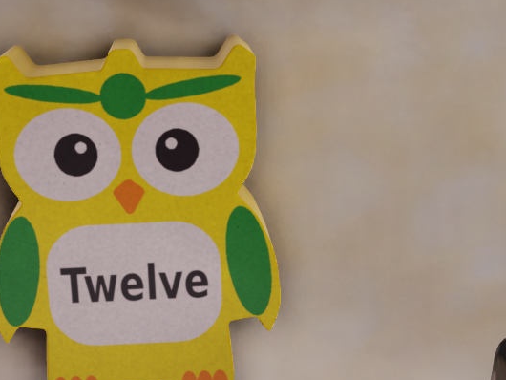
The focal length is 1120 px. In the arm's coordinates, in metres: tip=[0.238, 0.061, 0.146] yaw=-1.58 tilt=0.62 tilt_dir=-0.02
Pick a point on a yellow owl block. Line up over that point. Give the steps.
Yellow owl block: at (166, 157)
Spot straight below the gripper: (172, 209)
Gap right in the picture ≈ -0.001 m
Gap up in the picture ≈ 0.010 m
Picture right, in the arm's axes = (cos(yaw), sin(yaw)) = (cos(-1.58), sin(-1.58)) = (-0.009, -1.000)
Picture up, in the arm's axes = (-sin(yaw), cos(yaw)) = (1.000, -0.009)
Move = gap right * picture right + gap up * picture up = -0.001 * (-0.009, -1.000) + 0.010 * (1.000, -0.009) = (0.010, 0.001) m
Target = tip + move = (0.238, 0.061) + (0.010, 0.001) = (0.248, 0.062) m
Length of the move = sqrt(0.010^2 + 0.001^2) = 0.010 m
Lined up to begin with (within 0.02 m)? 0.010 < 0.02, so yes
